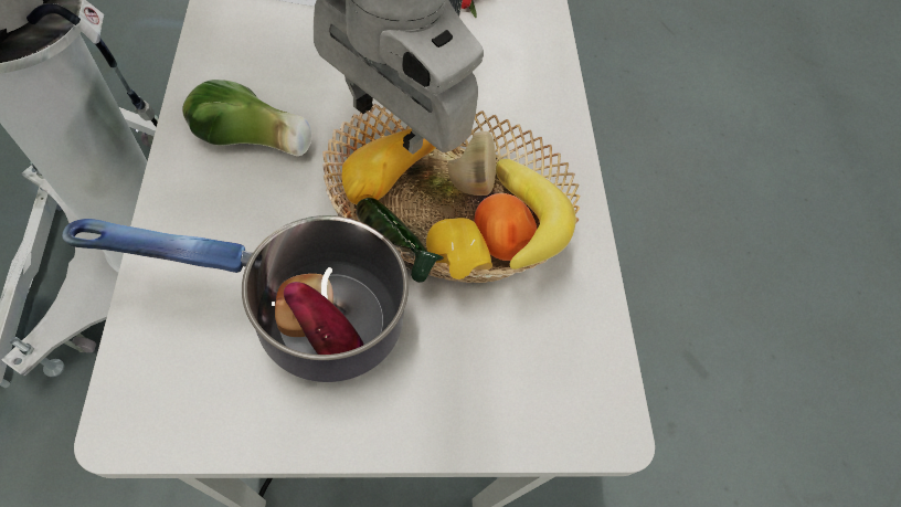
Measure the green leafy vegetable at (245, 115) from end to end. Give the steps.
Physical size ≈ 16.6 cm
Edge pixels: (182, 107), (309, 123)
Apparent size = sqrt((309 - 182)^2 + (123 - 107)^2) = 128 px
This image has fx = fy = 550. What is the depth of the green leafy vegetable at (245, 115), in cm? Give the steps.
Depth = focal length * physical size / apparent size = 550 * 16.6 / 128 = 71.3 cm
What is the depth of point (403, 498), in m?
1.268
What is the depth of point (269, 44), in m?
0.809
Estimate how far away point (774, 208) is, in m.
1.775
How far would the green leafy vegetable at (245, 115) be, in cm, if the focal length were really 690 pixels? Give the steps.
Depth = focal length * physical size / apparent size = 690 * 16.6 / 128 = 89.5 cm
